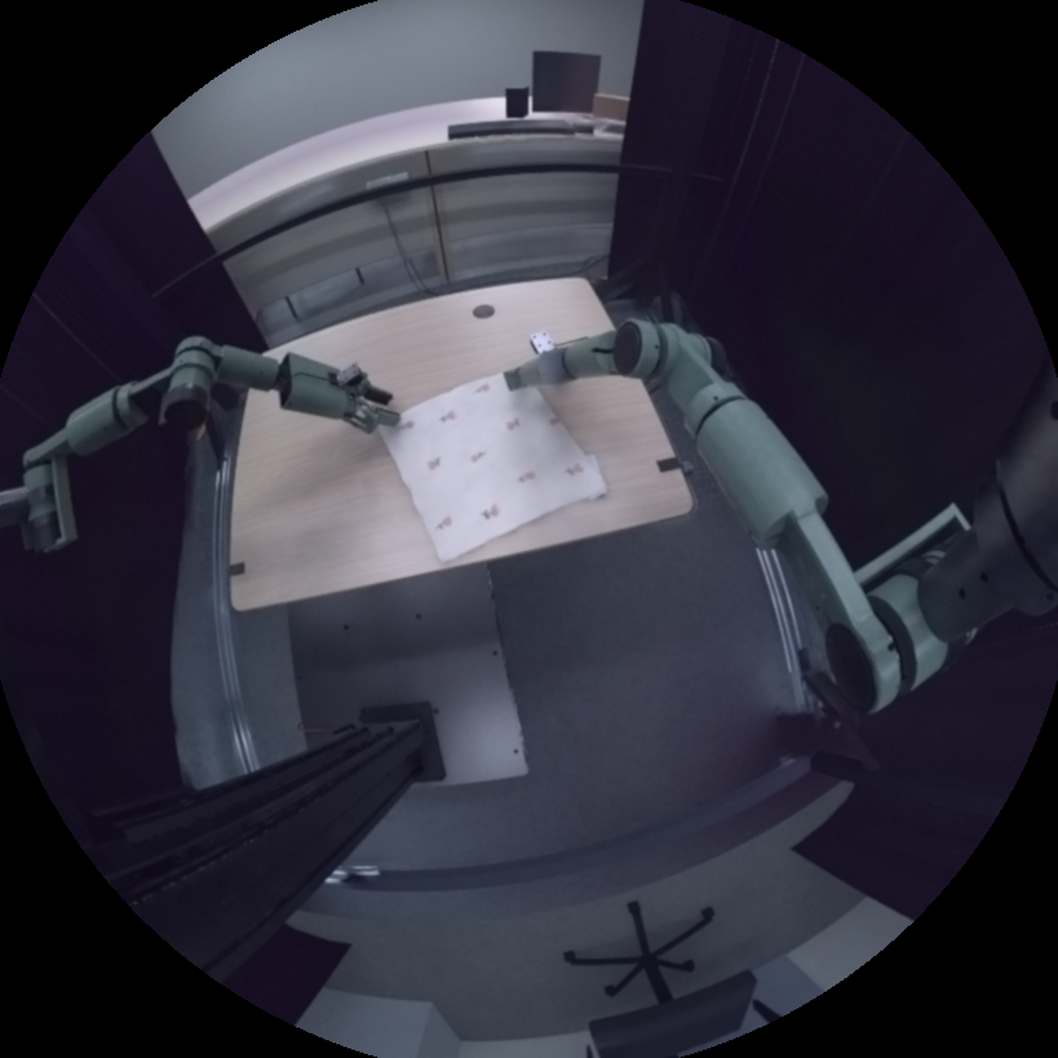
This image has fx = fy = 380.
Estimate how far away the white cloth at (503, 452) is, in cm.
60.8
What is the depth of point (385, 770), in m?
0.460
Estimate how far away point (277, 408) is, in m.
0.625
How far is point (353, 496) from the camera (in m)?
0.567
